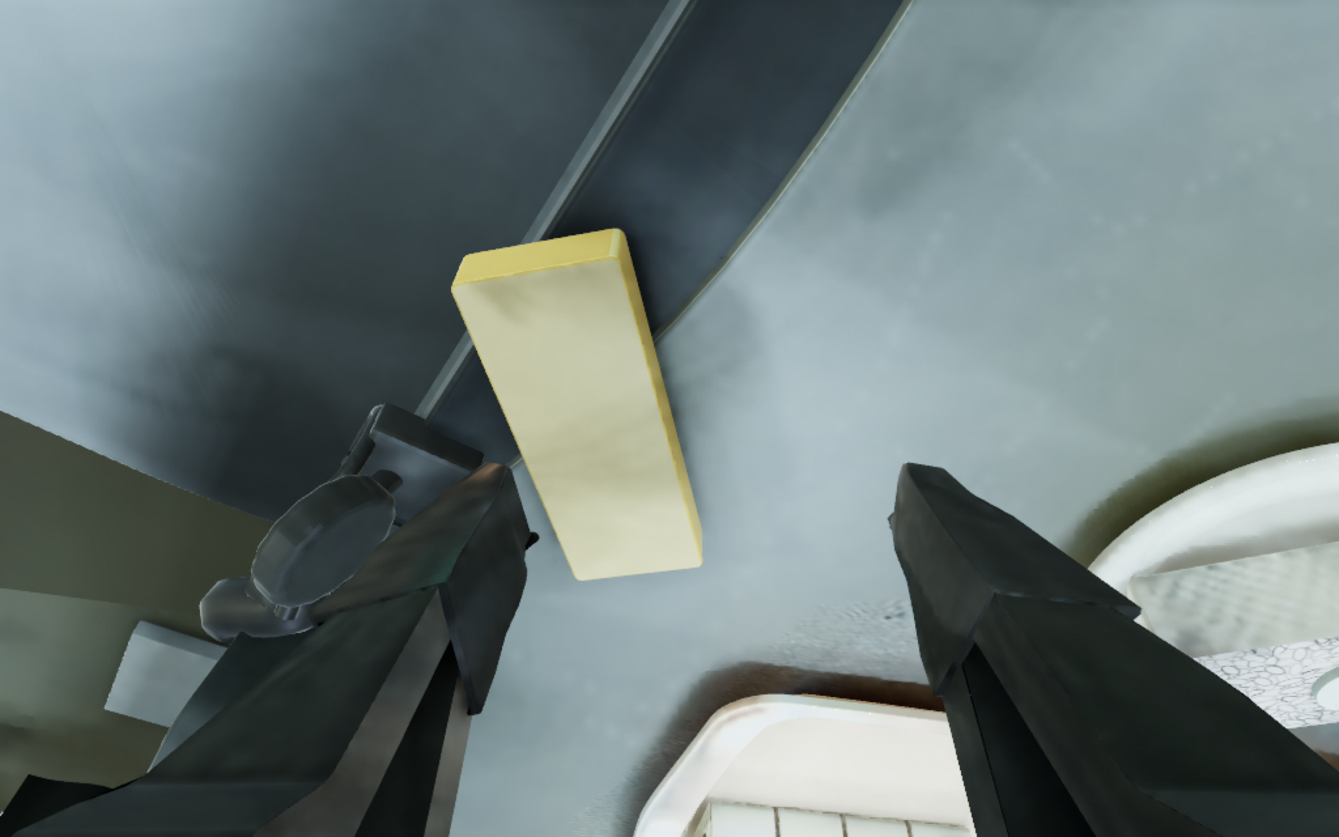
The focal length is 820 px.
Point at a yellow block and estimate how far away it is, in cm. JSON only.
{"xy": [636, 519], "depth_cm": 16.8}
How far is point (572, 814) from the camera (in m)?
0.280
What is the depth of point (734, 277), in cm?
14.3
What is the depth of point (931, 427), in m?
0.166
